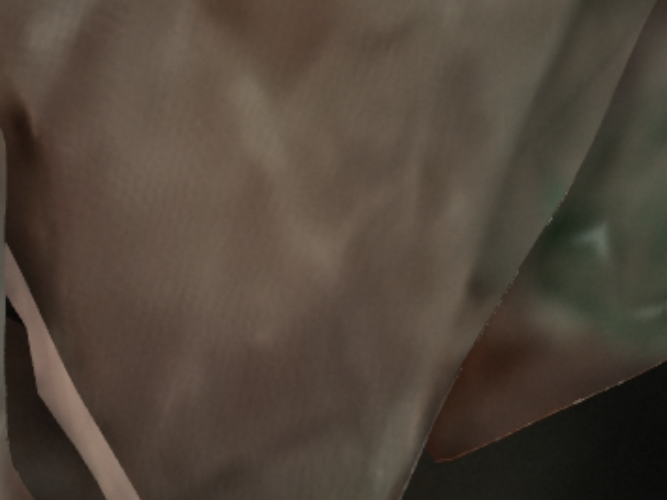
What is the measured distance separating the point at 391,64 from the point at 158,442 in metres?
0.095

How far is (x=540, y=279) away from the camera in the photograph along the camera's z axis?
2.246ft

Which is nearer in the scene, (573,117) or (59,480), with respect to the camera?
(573,117)

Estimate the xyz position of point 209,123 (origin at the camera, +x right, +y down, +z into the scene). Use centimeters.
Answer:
(-2.8, -2.8, 74.7)

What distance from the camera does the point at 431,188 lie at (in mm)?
696

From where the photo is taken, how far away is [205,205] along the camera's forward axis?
735mm

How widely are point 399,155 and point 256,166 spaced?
0.040m

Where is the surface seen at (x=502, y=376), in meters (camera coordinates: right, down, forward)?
(0.035, 0.026, 0.682)

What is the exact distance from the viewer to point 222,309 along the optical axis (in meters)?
0.717

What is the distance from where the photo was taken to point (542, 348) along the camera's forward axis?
0.678 m

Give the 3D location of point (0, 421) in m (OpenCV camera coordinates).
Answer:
(-0.068, 0.035, 0.687)

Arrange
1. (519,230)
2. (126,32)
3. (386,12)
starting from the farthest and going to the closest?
(126,32) > (386,12) > (519,230)

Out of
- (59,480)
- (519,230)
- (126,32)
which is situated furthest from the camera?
(59,480)

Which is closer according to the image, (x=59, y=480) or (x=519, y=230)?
(x=519, y=230)

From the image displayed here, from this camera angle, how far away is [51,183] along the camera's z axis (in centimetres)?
76.4

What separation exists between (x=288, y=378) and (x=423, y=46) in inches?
3.10

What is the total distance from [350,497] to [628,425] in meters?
0.271

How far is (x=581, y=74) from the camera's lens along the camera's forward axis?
683mm

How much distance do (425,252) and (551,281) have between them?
2.7 cm

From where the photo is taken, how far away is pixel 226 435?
700 mm

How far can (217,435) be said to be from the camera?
70.1 cm

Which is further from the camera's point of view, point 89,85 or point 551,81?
point 89,85

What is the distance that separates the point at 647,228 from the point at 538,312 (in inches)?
1.18
